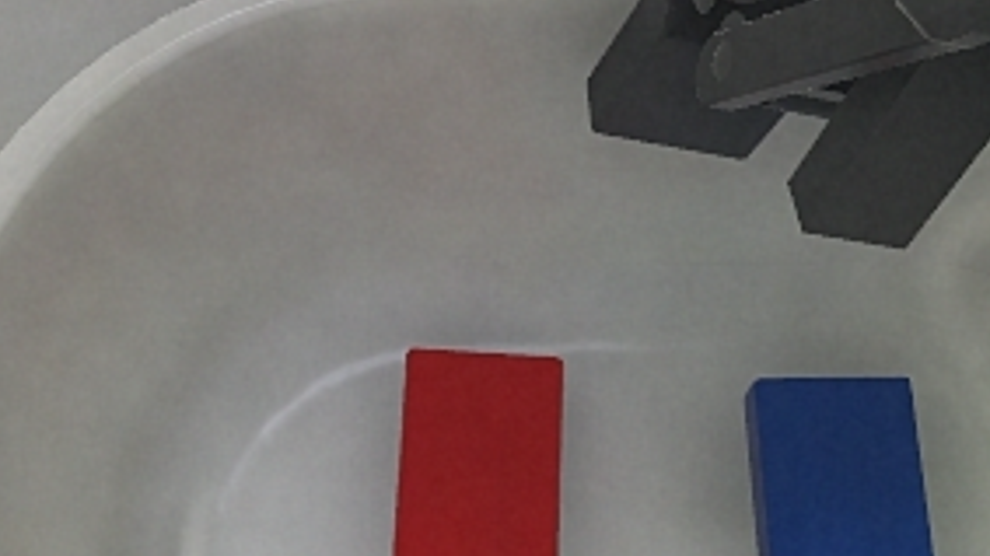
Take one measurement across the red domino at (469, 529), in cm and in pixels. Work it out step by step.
Actual size ≈ 2.0 cm
Edges: (395, 525), (559, 535)
Size in pixels = √((559 - 395)² + (535 - 525)²) = 164 px
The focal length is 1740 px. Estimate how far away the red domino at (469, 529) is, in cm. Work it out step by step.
Distance = focal length · actual size / size in pixels = 1740 · 2.0 / 164 = 21.2 cm
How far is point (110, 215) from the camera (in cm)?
18.2
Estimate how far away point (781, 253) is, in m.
0.221
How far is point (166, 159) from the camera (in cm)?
18.4
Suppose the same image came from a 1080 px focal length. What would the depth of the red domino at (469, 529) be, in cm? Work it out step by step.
Distance = focal length · actual size / size in pixels = 1080 · 2.0 / 164 = 13.2 cm
